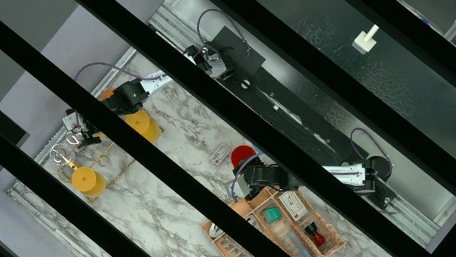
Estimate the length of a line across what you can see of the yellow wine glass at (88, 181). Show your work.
Actual span: about 7.8 cm
Endpoints: (83, 193), (94, 170)
Span in pixels = sqrt((94 - 83)^2 + (193 - 170)^2) = 25 px
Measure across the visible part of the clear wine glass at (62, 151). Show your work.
Actual span: about 6.8 cm
Endpoints: (62, 143), (62, 165)
Span in pixels = 165 - 143 = 22 px
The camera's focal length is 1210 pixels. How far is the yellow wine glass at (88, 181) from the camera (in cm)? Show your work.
Depth = focal length * actual span / span in pixels = 1210 * 7.8 / 25 = 377.5 cm
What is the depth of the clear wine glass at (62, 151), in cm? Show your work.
Depth = focal length * actual span / span in pixels = 1210 * 6.8 / 22 = 374.0 cm
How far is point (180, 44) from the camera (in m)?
4.08
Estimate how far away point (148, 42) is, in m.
1.95
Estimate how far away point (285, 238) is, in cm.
400.8
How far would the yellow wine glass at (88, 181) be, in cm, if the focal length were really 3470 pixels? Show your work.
Depth = focal length * actual span / span in pixels = 3470 * 7.8 / 25 = 1082.6 cm
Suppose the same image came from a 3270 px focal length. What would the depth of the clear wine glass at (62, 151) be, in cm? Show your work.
Depth = focal length * actual span / span in pixels = 3270 * 6.8 / 22 = 1010.7 cm
